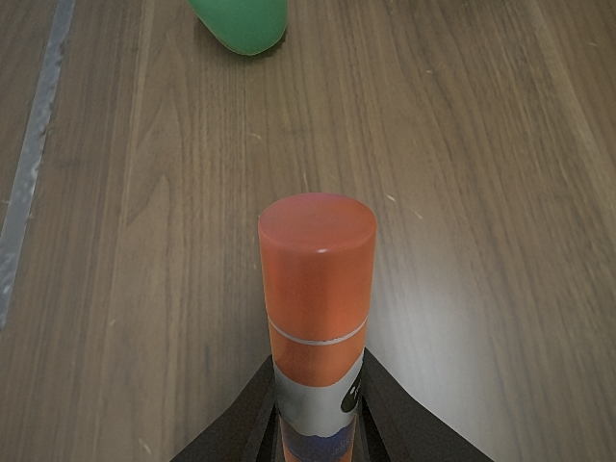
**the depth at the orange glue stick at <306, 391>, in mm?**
Around 83 mm.

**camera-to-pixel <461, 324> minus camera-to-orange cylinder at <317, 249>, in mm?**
By about 98 mm.

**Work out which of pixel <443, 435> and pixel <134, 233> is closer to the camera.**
That would be pixel <443, 435>.

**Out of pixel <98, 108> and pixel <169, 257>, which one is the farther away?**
Looks like pixel <98, 108>.

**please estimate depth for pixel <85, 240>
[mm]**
About 200 mm from the camera.

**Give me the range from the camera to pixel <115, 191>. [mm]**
209 mm, roughly.

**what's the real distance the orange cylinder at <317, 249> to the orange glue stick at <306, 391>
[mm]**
About 45 mm, straight-line.

